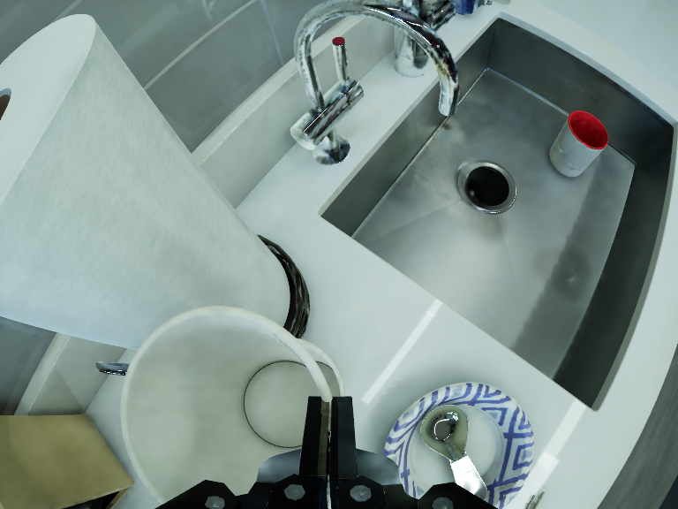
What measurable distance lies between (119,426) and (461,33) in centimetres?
80.0

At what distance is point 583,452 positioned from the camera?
0.282 m

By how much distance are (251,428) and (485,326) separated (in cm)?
41.5

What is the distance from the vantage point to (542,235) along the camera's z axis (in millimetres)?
540

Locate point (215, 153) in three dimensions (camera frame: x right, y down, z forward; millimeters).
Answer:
(-129, -106, 341)

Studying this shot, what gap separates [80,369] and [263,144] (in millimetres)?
356

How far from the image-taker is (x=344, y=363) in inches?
13.91

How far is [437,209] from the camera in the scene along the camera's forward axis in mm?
578

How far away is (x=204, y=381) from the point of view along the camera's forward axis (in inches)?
6.62

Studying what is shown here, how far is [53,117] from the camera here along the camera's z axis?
0.071 metres

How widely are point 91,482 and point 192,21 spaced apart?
1.593 feet

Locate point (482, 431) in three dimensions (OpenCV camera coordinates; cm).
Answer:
(14.9, 18.4, 31.0)

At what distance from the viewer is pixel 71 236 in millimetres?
92

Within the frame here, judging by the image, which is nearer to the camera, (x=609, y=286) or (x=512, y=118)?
(x=609, y=286)

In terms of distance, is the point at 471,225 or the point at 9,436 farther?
the point at 471,225

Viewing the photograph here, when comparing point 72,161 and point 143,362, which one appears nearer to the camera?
point 72,161

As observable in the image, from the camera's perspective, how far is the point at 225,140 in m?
0.342

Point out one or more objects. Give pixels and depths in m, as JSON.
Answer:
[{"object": "metal scoop", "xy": [451, 418], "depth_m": 0.309}, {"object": "faucet", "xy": [350, 85], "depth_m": 0.368}]
